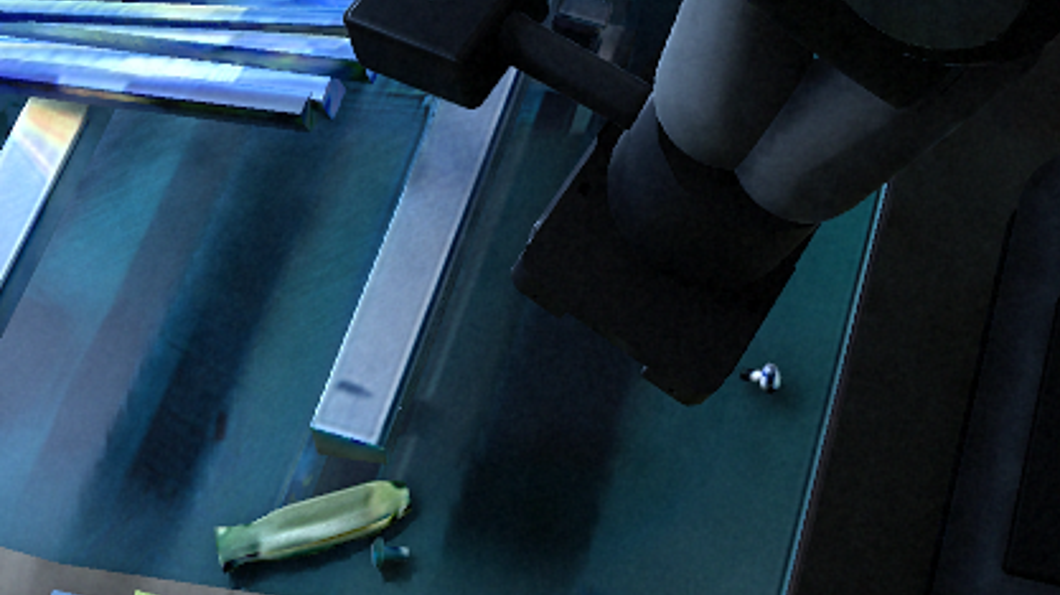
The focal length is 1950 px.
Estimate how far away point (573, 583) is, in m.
0.635
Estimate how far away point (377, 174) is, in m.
0.725
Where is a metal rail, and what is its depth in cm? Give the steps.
Position in the image: (397, 336)
Endpoints: (381, 248), (457, 276)
Apparent size = sqrt((457 - 381)^2 + (276 - 248)^2) = 81 px
Physical size ≈ 2.6 cm
Depth = focal length * physical size / apparent size = 1950 * 2.6 / 81 = 62.6 cm
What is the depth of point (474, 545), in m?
0.644
